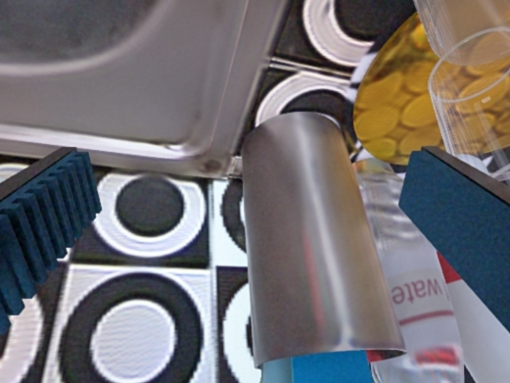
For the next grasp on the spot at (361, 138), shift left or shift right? Right, I think.
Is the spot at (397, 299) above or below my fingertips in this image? The spot at (397, 299) appears below the fingertips in the image.
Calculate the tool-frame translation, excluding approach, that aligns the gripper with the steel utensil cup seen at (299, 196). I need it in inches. Shift 1.2 inches right and 2.1 inches down.
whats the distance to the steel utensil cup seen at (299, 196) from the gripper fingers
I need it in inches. approx 4.7 inches
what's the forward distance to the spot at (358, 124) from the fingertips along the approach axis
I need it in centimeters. Looks like 16.5 centimeters.
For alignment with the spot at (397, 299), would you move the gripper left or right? My answer: right.
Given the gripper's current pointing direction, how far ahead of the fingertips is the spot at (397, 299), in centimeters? Something like 8.5 centimeters.
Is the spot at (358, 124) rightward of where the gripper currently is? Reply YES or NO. YES.
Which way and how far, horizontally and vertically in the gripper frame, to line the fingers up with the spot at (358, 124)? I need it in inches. Go 3.2 inches right and 1.0 inches down.
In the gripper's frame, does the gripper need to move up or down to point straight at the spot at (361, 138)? It's down.
